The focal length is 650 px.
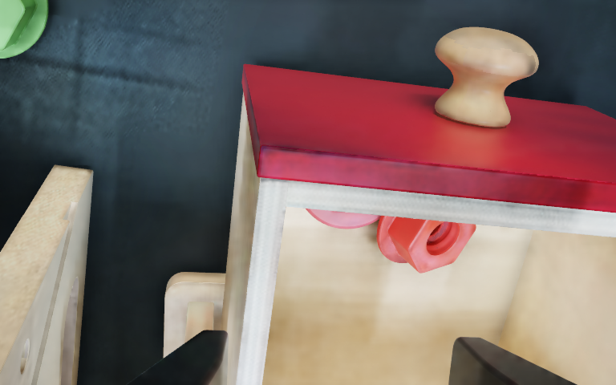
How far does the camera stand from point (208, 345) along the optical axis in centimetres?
9.4

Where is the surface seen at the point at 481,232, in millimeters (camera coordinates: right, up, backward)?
(62, -14, -230)

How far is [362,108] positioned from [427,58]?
0.062 metres

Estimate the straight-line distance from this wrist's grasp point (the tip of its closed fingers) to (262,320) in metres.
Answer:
0.029

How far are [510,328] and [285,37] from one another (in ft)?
0.440

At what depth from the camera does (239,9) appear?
200 millimetres

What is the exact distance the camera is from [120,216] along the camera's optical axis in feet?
0.731

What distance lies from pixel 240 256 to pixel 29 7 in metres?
0.097

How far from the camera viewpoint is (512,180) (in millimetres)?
126

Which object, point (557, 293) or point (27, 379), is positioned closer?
point (27, 379)

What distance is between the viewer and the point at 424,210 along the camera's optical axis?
5.00 inches

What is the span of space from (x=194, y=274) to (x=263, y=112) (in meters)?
0.106

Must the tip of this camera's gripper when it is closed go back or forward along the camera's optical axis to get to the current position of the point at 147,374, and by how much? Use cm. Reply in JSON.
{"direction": "back", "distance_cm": 2.6}

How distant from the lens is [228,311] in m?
0.189

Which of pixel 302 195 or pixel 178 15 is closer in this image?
pixel 302 195

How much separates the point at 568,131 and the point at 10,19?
0.513ft

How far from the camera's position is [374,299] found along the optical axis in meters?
0.235

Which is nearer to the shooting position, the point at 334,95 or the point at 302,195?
the point at 302,195

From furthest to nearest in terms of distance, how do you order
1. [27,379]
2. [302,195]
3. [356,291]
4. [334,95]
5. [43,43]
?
[356,291], [43,43], [334,95], [27,379], [302,195]

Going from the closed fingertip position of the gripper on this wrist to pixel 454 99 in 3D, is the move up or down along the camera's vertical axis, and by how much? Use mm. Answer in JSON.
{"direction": "up", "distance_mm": 52}

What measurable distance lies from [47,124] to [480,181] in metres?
0.144

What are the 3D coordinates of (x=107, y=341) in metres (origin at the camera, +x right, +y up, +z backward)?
(-0.075, -0.056, -0.242)

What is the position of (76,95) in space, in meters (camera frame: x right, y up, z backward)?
(-0.073, 0.031, -0.205)

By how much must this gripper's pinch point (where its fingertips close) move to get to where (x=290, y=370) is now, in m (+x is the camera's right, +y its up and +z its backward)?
(-0.012, -0.038, -0.135)

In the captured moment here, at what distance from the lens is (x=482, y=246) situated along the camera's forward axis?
232mm

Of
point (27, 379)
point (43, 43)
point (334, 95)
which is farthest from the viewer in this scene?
point (43, 43)

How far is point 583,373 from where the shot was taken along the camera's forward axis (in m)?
0.195
